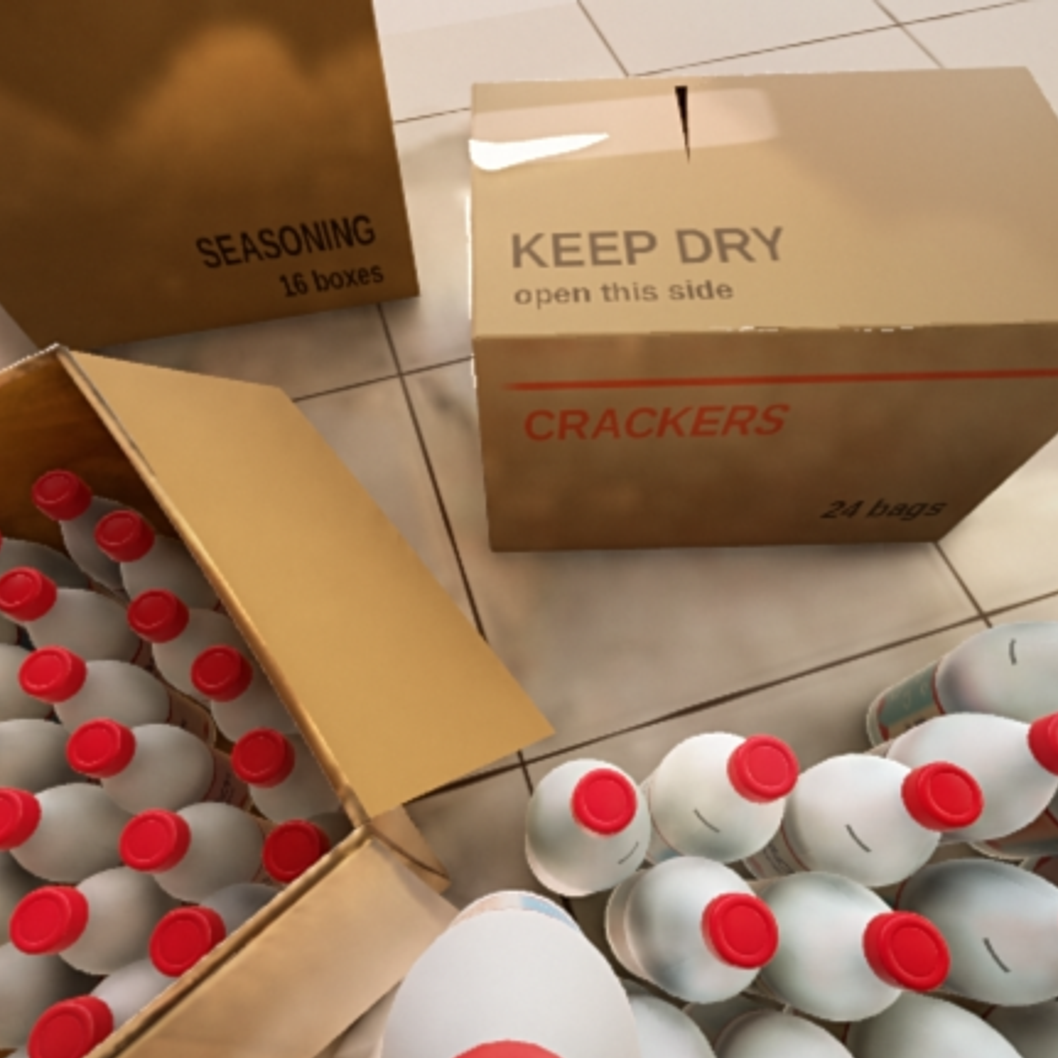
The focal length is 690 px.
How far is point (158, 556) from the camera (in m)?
0.428
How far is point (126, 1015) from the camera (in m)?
0.321
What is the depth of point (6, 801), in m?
0.343
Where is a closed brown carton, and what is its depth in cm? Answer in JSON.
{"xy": [627, 398], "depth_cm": 42.4}
